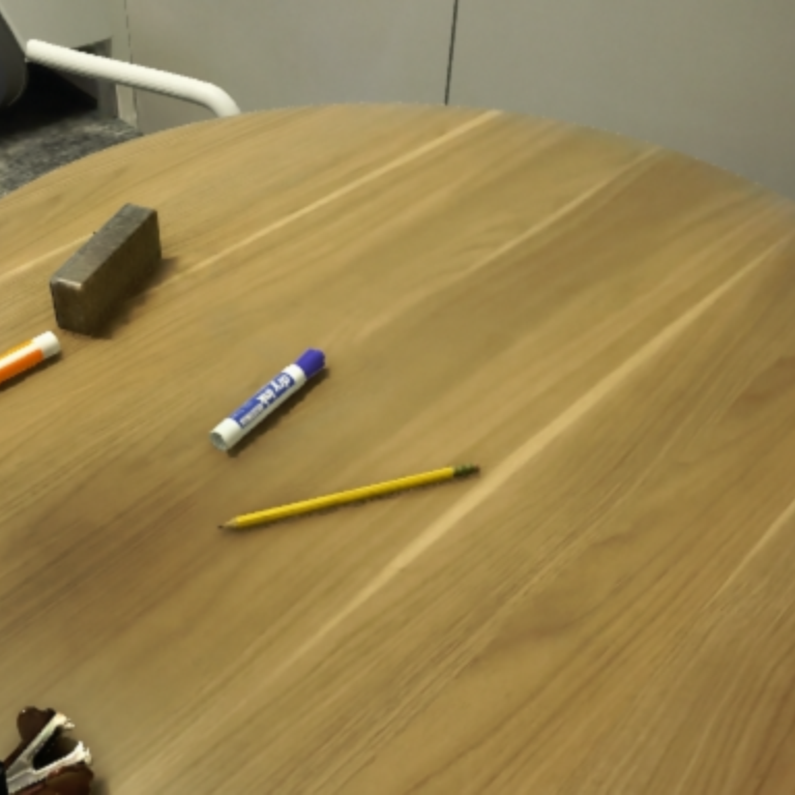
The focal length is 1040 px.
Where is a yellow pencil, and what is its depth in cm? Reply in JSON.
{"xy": [415, 483], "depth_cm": 71.3}
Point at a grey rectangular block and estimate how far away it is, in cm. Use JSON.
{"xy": [137, 251], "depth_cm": 87.8}
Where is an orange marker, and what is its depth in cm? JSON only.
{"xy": [34, 352], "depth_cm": 80.0}
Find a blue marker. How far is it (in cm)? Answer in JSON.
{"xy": [243, 423], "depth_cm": 74.2}
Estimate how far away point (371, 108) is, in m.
1.15
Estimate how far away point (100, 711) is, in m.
0.58
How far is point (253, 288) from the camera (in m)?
0.89
